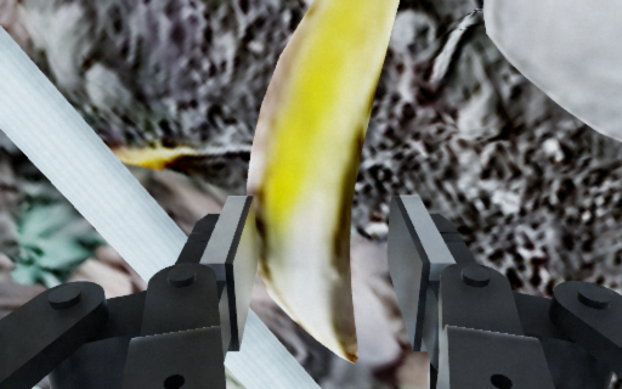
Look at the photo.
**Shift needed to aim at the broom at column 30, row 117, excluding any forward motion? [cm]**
That's 10.5 centimetres to the left and 1.8 centimetres up.

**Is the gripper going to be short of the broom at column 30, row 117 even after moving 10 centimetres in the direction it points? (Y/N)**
N

